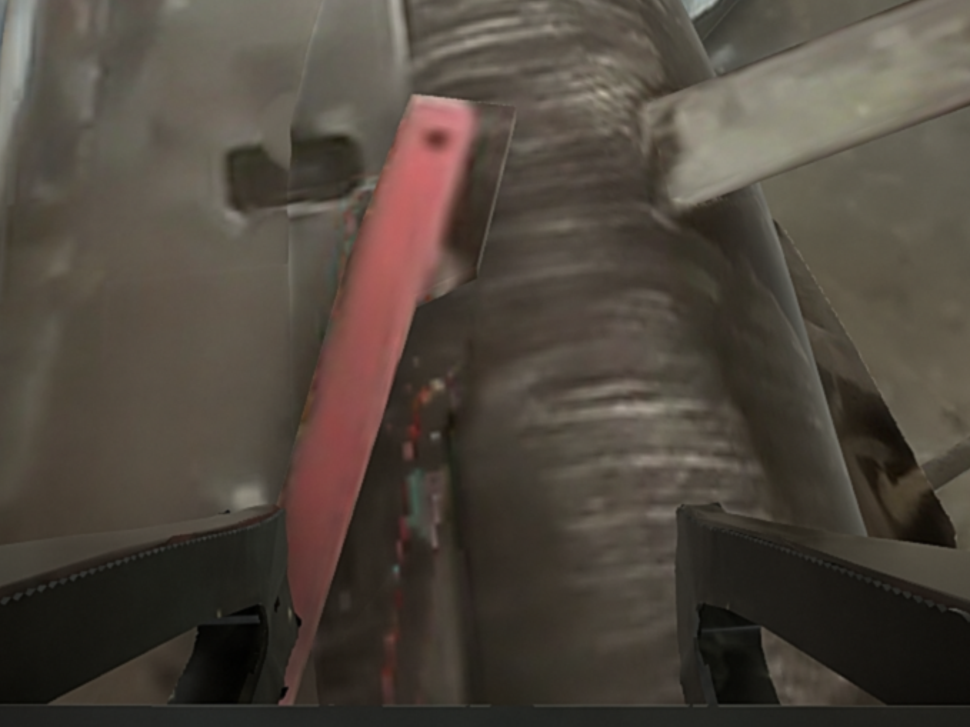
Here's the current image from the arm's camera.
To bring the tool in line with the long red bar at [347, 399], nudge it left.
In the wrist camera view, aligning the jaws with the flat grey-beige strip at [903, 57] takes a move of 7 cm right and 6 cm up.
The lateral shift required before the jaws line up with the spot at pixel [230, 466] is 4 cm left.
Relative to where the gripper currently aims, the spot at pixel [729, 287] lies 4 cm right and 2 cm up.
